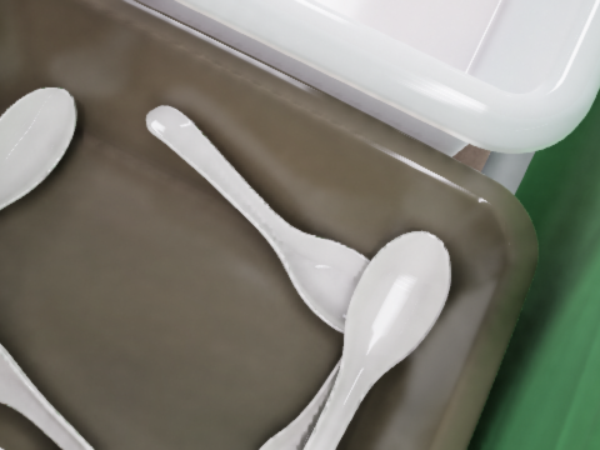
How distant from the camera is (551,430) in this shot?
29.1 centimetres

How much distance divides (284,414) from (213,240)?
0.096m

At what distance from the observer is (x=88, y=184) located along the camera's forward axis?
0.452m

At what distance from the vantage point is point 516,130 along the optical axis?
1.086ft

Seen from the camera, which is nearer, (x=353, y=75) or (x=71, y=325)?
(x=353, y=75)

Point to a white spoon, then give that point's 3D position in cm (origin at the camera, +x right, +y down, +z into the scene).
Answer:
[21,155], at (-14.5, -3.6, 44.7)

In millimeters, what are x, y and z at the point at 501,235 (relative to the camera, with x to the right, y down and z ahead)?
(88, 5, 382)

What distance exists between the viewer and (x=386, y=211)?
414mm

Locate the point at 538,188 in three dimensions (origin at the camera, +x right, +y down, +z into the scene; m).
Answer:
(0.133, -0.021, 0.492)

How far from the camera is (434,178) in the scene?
15.19 inches

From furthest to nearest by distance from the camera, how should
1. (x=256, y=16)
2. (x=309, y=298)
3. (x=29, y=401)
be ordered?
(x=309, y=298)
(x=29, y=401)
(x=256, y=16)

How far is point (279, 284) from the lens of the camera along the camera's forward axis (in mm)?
447

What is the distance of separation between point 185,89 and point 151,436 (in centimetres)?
16.5

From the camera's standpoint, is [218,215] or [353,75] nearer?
[353,75]

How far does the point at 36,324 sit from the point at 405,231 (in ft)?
0.607

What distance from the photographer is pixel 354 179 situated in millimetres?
407

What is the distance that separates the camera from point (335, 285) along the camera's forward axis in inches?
17.63

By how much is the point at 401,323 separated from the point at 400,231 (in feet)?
0.144
